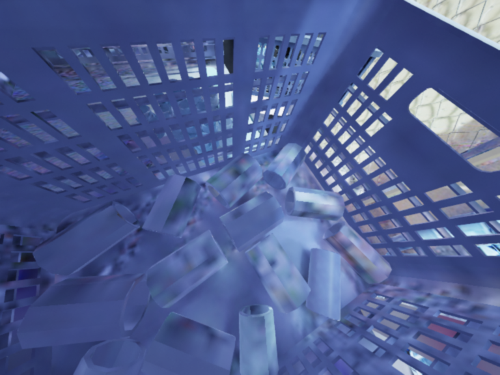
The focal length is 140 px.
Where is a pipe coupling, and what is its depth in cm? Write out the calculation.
Location: (357, 246)
Opposite edges: (347, 264), (367, 243)
Size in pixels = sqrt((367 - 347)^2 + (264 - 243)^2) = 29 px
Actual size ≈ 4.3 cm
Distance from the camera = focal length * actual size / size in pixels = 140 * 4.3 / 29 = 20.8 cm
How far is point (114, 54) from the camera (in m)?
0.39
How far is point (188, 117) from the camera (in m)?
0.17
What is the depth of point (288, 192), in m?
0.26
